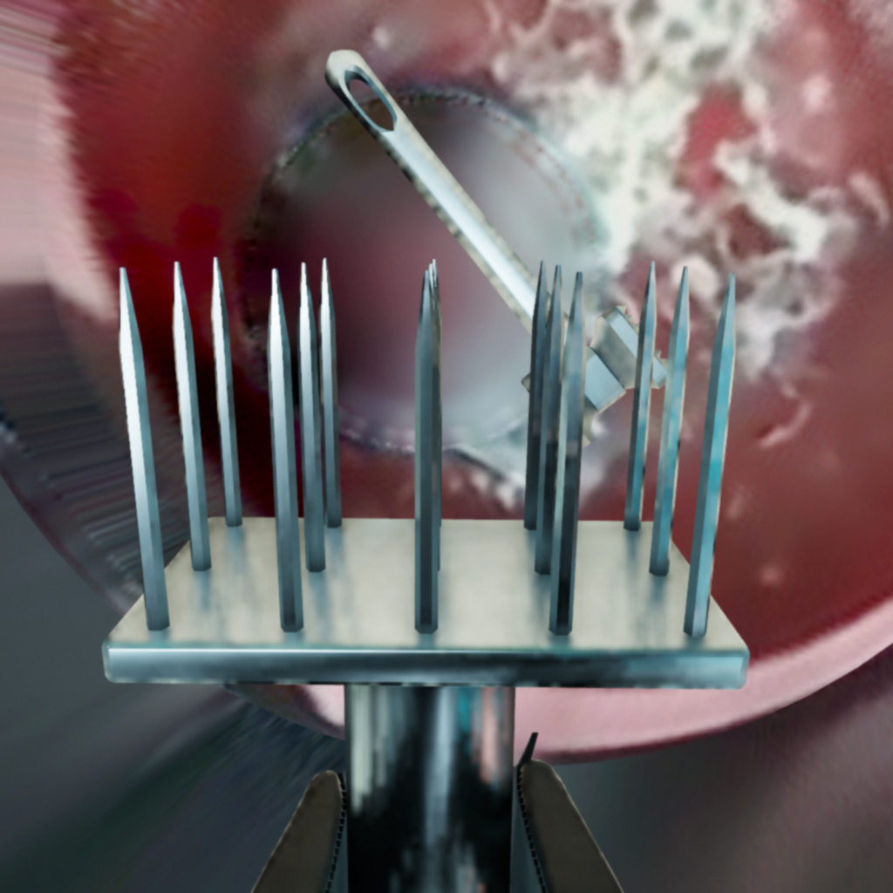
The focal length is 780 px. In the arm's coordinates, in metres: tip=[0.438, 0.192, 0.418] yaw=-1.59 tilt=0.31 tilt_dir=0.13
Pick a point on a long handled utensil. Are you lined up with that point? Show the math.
Long handled utensil: at (424, 163)
Spot straight below the gripper: (464, 421)
Gap right in the picture ~ -0.022 m
Gap up in the picture ~ 0.132 m
Picture right, in the arm's axes = (cos(yaw), sin(yaw)) = (cos(-1.59), sin(-1.59)) = (-0.019, -1.000)
Picture up, in the arm's axes = (-sin(yaw), cos(yaw)) = (1.000, -0.019)
Move = gap right * picture right + gap up * picture up = -0.022 * (-0.019, -1.000) + 0.132 * (1.000, -0.019) = (0.132, 0.019) m
Target = tip + move = (0.438, 0.192) + (0.132, 0.019) = (0.570, 0.211) m
Distance to move = sqrt(0.132**2 + 0.019**2) = 0.133 m
Lined up (within 0.02 m)? 0.133 >= 0.02, so no
